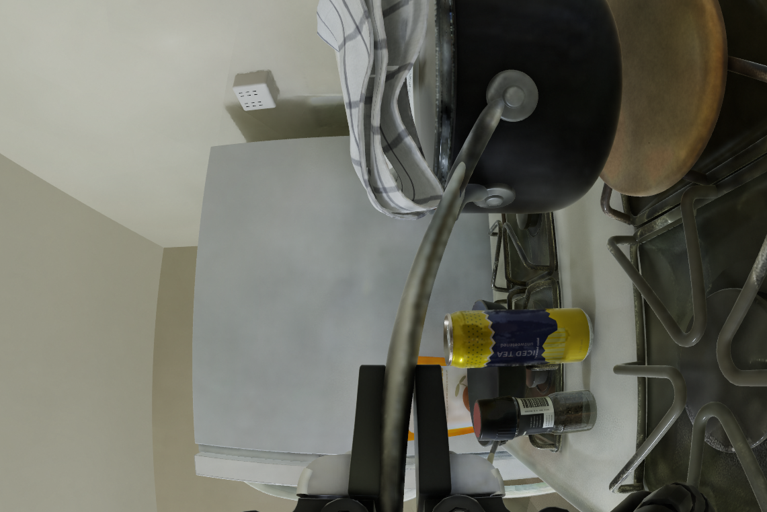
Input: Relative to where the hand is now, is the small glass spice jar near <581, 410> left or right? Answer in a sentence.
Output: Compared with the jaws, the small glass spice jar near <581, 410> is off to the right.
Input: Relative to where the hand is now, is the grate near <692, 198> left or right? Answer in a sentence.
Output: Compared with the jaws, the grate near <692, 198> is off to the right.
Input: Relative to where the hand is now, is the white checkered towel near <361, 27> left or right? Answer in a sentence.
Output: Compared with the jaws, the white checkered towel near <361, 27> is off to the left.
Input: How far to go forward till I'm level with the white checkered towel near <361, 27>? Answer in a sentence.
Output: Along the tool axis, the white checkered towel near <361, 27> sits beyond the tool tip by 13.5 cm.
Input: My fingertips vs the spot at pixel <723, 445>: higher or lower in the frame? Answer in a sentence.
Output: In the frame, the fingertips appear higher than the spot at pixel <723, 445>.
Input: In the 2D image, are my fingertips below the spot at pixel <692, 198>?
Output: Yes.
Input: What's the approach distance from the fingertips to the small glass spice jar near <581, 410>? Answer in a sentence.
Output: The forward offset of the small glass spice jar near <581, 410> from the gripper's fingertips along the tool axis is 11.1 cm.
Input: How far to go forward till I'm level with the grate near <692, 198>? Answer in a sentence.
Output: Measured along the approach axis, the fingertips are short of the grate near <692, 198> by 10.6 cm.
